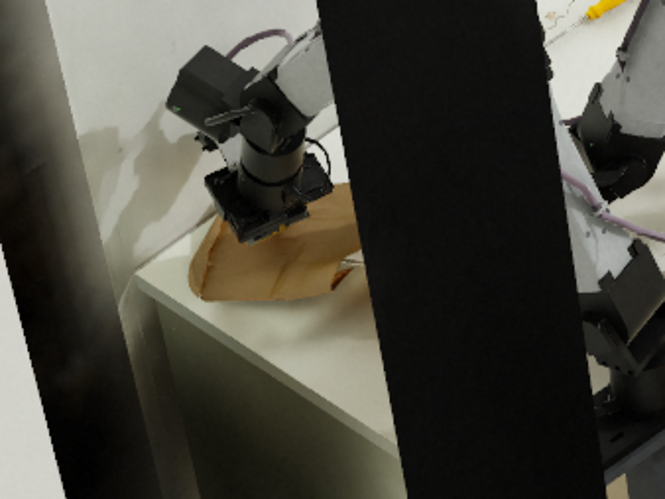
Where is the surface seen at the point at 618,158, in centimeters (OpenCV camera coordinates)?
(25.4, -8.1, 400.9)

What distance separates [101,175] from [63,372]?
0.664ft

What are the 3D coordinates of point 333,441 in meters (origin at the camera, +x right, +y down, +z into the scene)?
(0.001, 0.175, 4.116)

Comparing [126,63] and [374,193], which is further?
[126,63]

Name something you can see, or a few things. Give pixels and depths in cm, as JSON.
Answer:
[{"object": "yellow handled screwdriver", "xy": [597, 10], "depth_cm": 438.0}]

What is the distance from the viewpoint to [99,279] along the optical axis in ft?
13.715

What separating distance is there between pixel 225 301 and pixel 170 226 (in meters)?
0.104

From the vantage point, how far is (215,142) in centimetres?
413.6

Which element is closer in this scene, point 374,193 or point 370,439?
point 374,193

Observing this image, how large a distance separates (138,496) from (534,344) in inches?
36.03

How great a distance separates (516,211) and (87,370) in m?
0.884

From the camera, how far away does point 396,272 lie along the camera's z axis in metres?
3.362

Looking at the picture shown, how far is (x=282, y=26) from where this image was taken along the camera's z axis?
13.800 feet

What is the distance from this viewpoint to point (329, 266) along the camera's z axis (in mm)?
4124

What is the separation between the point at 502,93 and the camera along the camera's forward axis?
3.359 meters

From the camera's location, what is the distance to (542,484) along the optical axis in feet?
11.853

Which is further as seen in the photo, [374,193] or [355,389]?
[355,389]

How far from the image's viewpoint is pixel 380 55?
3.241 meters
